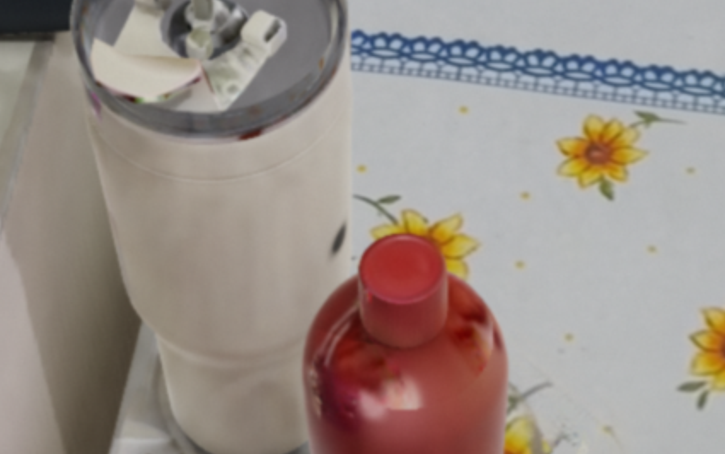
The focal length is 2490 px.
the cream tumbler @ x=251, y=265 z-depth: 1.0 metres
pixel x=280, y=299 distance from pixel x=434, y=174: 0.2 metres
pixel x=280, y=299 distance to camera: 1.0 metres
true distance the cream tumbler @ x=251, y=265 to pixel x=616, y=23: 0.4 metres
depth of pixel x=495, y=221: 1.2 metres
